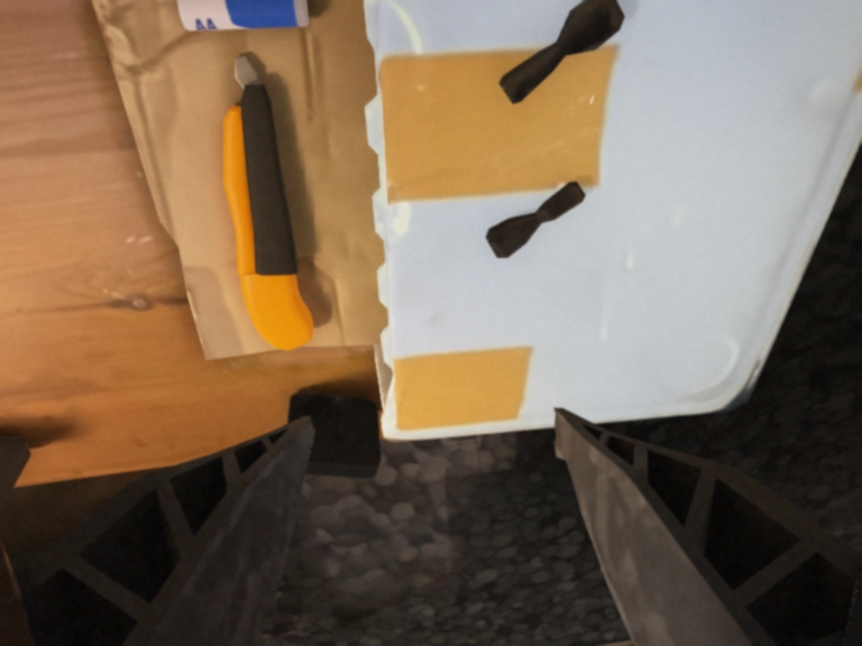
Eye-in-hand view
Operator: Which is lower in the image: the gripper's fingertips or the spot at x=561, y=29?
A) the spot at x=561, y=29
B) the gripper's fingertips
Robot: B
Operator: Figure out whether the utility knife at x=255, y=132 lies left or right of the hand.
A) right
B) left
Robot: B
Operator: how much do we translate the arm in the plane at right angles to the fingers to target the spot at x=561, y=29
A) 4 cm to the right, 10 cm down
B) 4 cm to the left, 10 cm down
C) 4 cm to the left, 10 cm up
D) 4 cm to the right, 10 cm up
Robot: D
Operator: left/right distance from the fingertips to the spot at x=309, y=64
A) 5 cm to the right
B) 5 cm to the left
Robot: B
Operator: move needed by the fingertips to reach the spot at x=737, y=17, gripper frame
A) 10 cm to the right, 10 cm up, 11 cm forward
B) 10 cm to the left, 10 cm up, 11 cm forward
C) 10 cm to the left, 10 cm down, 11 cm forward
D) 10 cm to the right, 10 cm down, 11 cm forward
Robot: A
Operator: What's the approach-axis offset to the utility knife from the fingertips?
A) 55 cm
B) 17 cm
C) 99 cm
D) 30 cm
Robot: B
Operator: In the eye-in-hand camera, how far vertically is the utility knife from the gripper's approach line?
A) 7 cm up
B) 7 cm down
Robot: A
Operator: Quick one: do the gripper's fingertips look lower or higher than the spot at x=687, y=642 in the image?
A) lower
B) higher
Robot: B
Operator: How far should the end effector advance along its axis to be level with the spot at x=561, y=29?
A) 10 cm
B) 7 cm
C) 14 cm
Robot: A
